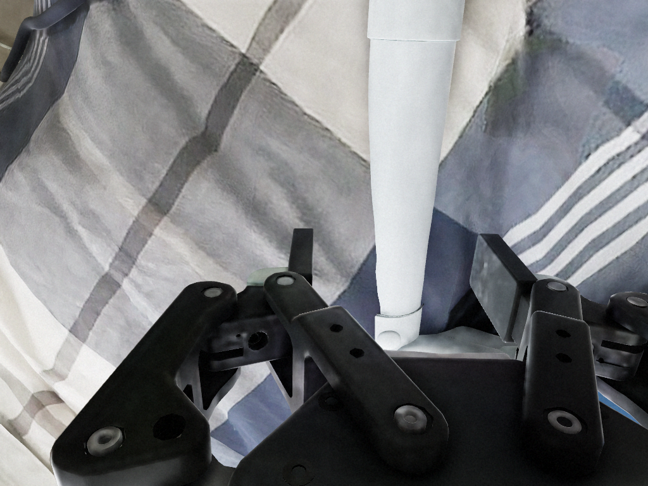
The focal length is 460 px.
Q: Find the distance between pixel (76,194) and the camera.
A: ~196 mm
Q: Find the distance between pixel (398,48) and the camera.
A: ~148 mm
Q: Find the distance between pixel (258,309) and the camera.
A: ~121 mm
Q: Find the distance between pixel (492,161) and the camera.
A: ~183 mm
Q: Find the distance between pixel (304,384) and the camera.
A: ~104 mm
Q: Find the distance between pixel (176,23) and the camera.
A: ~178 mm
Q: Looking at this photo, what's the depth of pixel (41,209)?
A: ~205 mm
